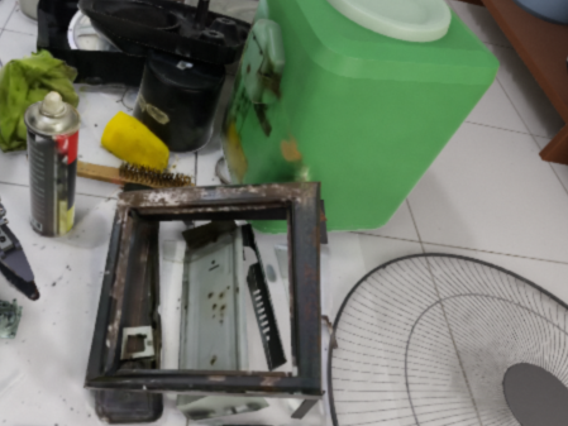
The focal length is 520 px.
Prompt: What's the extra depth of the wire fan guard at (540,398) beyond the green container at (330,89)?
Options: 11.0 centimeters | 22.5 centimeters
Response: 11.0 centimeters

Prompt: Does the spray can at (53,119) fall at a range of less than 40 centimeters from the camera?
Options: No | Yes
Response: No

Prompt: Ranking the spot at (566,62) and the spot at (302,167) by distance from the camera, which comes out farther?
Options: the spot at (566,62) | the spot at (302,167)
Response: the spot at (566,62)

